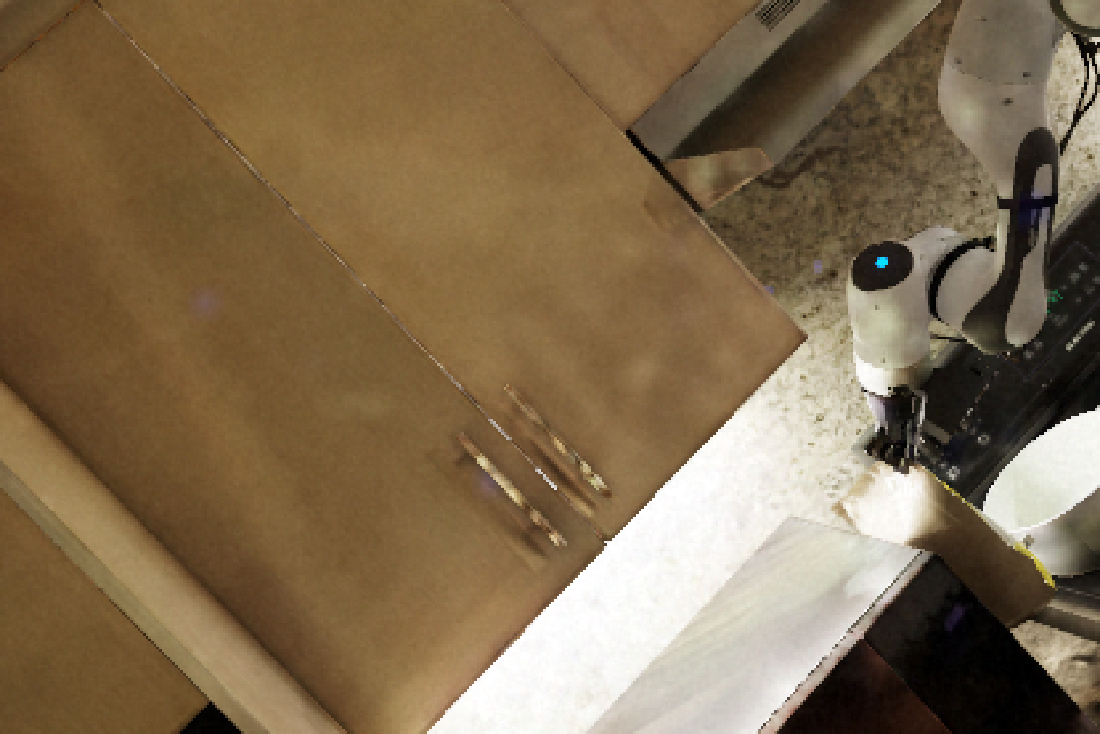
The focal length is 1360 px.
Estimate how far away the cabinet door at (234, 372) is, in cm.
169.7
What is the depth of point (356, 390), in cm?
175.7
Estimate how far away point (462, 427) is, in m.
1.777
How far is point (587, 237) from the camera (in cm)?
182.7
